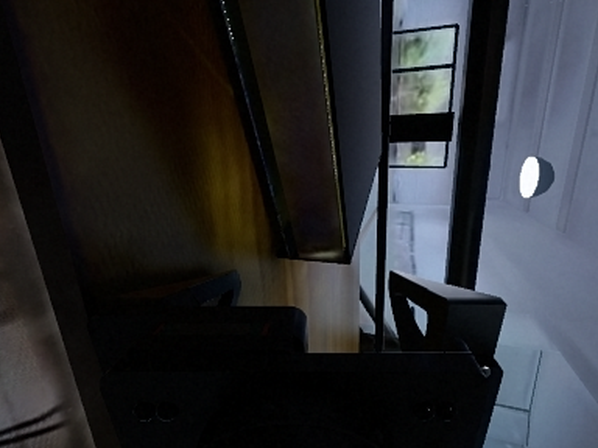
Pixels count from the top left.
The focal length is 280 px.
Comparing the spot at x=338, y=235 with the black box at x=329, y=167, the fingertips are nearer to the spot at x=338, y=235.
Between the spot at x=291, y=159 and the spot at x=184, y=63, the end effector is closest to the spot at x=291, y=159.
